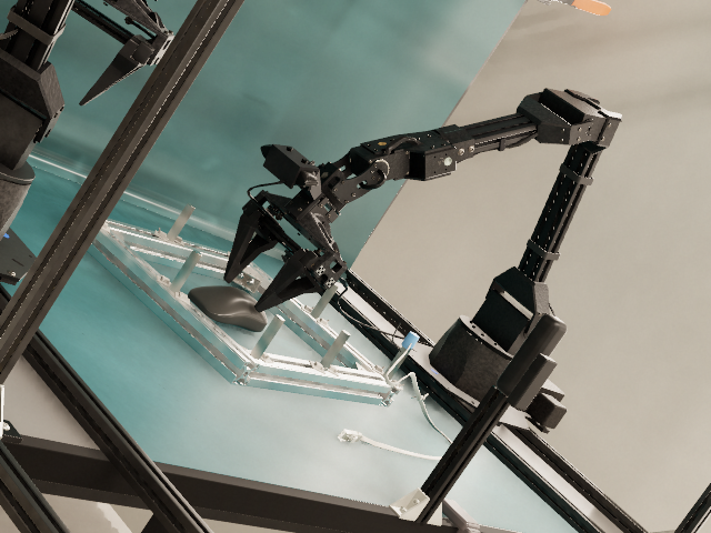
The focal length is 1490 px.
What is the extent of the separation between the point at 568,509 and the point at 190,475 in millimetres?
765

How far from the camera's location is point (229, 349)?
159.0 centimetres

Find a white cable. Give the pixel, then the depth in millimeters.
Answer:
(420,402), 1918 millimeters

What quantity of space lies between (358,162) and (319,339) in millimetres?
253

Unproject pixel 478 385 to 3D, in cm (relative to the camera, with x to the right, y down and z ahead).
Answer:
(16.8, 16.3, 204.6)

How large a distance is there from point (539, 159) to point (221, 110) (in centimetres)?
68.9

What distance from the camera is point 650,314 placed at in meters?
2.372

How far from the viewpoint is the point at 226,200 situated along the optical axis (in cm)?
219.3

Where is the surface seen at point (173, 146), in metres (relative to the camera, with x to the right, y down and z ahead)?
(-0.252, -0.167, 2.077)

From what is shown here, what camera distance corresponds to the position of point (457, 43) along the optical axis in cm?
232.8

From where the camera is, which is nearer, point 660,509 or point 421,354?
point 421,354

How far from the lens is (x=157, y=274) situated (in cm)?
167.5

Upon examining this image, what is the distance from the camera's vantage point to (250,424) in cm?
150.2

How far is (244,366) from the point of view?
1.583 meters

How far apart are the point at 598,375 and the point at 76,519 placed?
1.089 meters

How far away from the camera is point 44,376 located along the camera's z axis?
4.186ft

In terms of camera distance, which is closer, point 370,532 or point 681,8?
point 370,532

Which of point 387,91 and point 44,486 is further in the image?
point 387,91

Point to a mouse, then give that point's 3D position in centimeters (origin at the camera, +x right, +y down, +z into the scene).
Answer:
[233, 303], at (-14.4, 4.4, 177.1)
